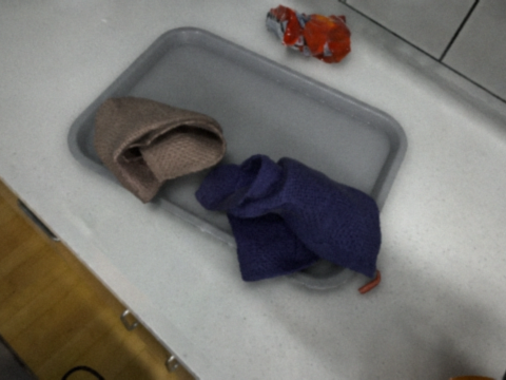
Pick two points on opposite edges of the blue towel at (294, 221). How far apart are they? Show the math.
Real size ≈ 18.9 cm
Opposite edges: (226, 215), (380, 230)
Size in the image = √((380 - 226)² + (230 - 215)²) = 155 px
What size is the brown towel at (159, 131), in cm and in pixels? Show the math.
Real size ≈ 12.8 cm
Opposite edges: (104, 163), (196, 111)
Size in the image = √((196 - 104)² + (163 - 111)²) = 106 px
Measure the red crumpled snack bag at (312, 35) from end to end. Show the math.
Real size ≈ 14.1 cm
Opposite edges: (266, 27), (350, 42)
Size in the image = √((350 - 266)² + (42 - 27)²) = 85 px
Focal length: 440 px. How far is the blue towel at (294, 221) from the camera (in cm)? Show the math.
Distance from the camera = focal length · real size / size in the image = 440 · 18.9 / 155 = 53.7 cm
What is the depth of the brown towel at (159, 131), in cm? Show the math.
Distance from the camera = focal length · real size / size in the image = 440 · 12.8 / 106 = 53.1 cm
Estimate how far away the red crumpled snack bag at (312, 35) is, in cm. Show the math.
Distance from the camera = focal length · real size / size in the image = 440 · 14.1 / 85 = 73.0 cm
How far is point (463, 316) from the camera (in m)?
0.519
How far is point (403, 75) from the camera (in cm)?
71.8
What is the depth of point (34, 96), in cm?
62.2
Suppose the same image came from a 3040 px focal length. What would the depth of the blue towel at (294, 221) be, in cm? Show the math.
Distance from the camera = focal length · real size / size in the image = 3040 · 18.9 / 155 = 370.7 cm
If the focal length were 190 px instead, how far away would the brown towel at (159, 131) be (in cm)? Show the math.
Distance from the camera = focal length · real size / size in the image = 190 · 12.8 / 106 = 22.9 cm
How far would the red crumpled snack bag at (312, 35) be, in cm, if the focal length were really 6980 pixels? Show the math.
Distance from the camera = focal length · real size / size in the image = 6980 · 14.1 / 85 = 1157.9 cm
